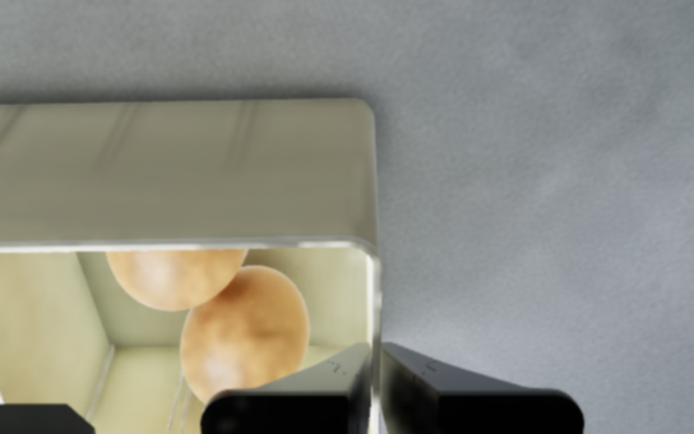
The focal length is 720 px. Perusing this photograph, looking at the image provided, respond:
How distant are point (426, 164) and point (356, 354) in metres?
0.075

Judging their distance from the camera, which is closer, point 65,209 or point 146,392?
point 65,209

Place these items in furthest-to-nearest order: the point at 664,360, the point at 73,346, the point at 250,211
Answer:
the point at 664,360, the point at 73,346, the point at 250,211

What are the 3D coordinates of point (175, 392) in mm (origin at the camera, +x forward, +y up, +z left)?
(273, -67, 65)

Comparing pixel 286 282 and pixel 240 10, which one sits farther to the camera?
pixel 286 282

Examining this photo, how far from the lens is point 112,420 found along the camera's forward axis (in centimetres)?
26.4

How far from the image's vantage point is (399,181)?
0.241 m

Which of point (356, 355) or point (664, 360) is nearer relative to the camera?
point (356, 355)

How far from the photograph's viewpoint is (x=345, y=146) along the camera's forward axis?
0.642 feet

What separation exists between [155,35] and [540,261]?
15.4 cm

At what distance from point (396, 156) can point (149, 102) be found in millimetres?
79

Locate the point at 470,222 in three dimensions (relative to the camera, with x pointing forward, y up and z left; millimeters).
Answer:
(252, -2, -43)

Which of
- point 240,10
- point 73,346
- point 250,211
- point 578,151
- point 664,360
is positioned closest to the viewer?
point 250,211

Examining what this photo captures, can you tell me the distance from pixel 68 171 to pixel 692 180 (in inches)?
7.68

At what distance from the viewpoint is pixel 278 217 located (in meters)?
0.172

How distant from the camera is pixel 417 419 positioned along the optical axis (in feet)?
0.518

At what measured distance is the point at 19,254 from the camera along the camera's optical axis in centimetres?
21.5

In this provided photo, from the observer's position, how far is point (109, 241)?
0.545 ft

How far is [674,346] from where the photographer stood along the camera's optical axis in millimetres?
293

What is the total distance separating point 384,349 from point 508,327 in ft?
0.340

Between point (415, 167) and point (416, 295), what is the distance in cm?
6.0

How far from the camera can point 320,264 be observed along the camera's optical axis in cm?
26.1

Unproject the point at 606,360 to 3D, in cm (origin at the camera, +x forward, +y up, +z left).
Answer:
(29.8, -5.9, -10.7)
